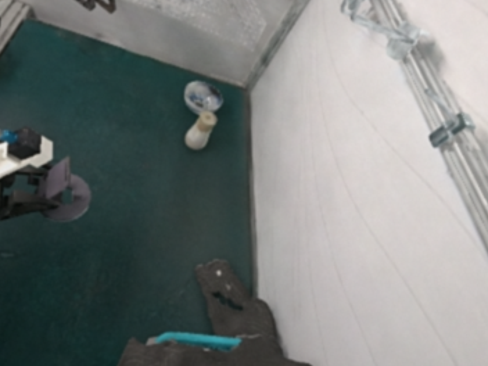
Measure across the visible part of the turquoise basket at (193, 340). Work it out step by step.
Physical size ≈ 14.3 cm
Opposite edges: (159, 336), (237, 345)
Size in the image = √((237 − 159)² + (345 − 336)²) = 79 px
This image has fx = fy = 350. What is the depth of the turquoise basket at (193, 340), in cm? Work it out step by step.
Distance = focal length × physical size / size in the image = 350 × 14.3 / 79 = 63.4 cm
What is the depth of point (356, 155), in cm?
63.0
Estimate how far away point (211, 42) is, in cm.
113.9
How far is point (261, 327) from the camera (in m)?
0.702
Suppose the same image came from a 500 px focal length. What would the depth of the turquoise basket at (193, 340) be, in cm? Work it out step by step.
Distance = focal length × physical size / size in the image = 500 × 14.3 / 79 = 90.5 cm
